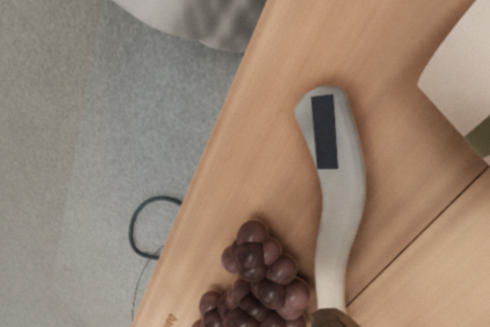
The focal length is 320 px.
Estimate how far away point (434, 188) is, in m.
0.175
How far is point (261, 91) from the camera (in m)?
0.199
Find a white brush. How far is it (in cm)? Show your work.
Pixel: (339, 227)
Edges: (323, 85), (345, 272)
Apparent size = sqrt((345 - 323)**2 + (272 - 85)**2) = 188 px
Real size ~ 11.1 cm
Distance from the camera = focal length * real size / apparent size = 320 * 11.1 / 188 = 18.9 cm
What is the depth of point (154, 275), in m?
0.310
